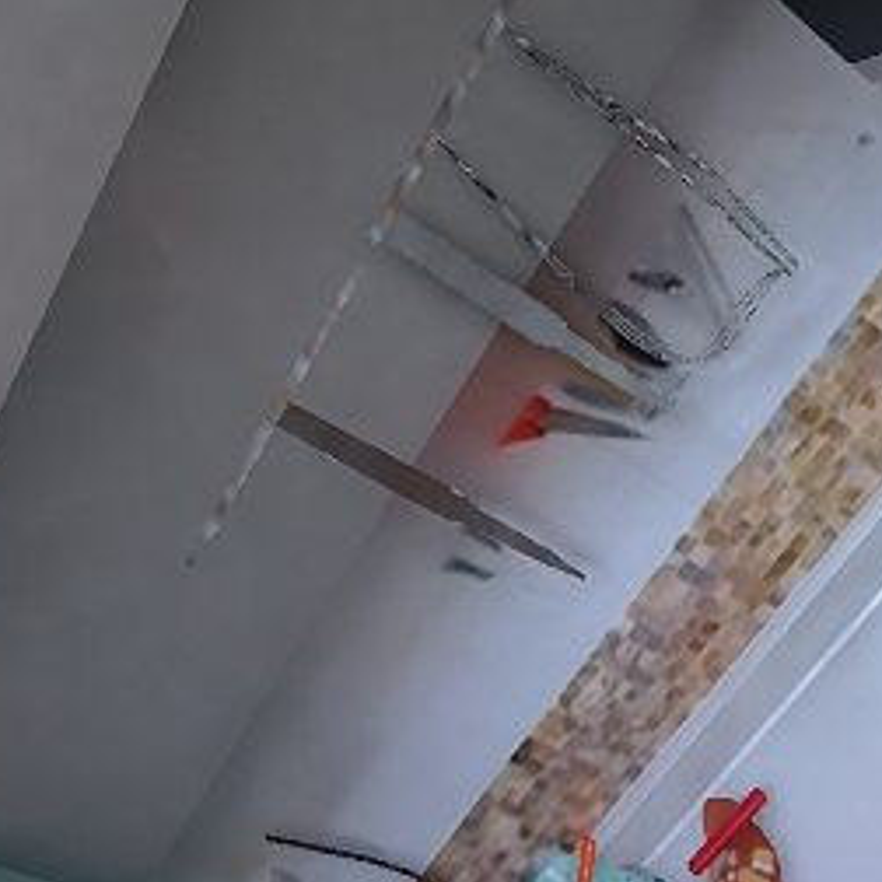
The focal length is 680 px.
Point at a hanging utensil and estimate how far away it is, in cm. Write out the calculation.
Position in the image: (530, 316)
Opposite edges: (388, 222), (678, 416)
Apparent size = √((678 - 388)² + (416 - 222)²) = 349 px
True size ≈ 27.8 cm
Distance = focal length × true size / apparent size = 680 × 27.8 / 349 = 54.2 cm
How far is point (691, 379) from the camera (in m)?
0.584
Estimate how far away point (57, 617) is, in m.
0.589
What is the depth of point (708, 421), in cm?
59.9
